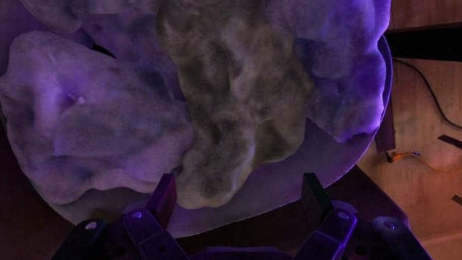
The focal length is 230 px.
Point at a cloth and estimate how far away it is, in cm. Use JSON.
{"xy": [223, 62], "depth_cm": 25.4}
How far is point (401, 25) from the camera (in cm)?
95.1
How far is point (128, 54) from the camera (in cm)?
29.9
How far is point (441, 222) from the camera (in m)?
1.301
